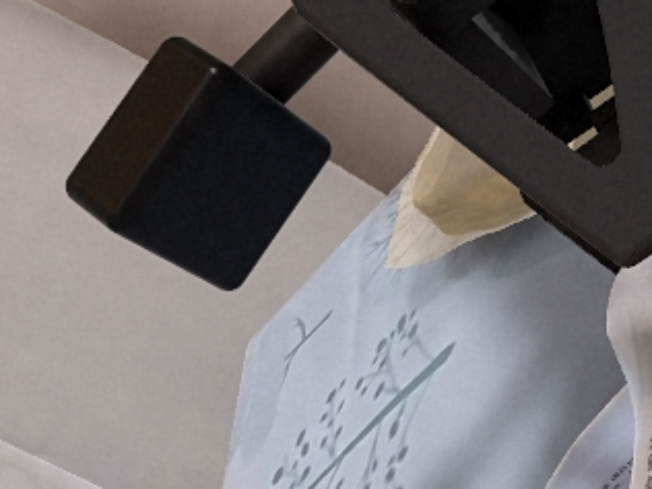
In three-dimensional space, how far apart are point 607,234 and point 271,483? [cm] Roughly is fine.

33 centimetres

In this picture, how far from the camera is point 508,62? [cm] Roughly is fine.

29 centimetres

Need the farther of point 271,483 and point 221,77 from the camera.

Point 271,483

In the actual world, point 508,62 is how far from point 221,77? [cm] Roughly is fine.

6 centimetres

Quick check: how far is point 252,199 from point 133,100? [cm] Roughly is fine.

3 centimetres

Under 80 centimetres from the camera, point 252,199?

Yes

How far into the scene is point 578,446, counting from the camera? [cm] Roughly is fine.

31 centimetres

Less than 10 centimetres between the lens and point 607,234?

No

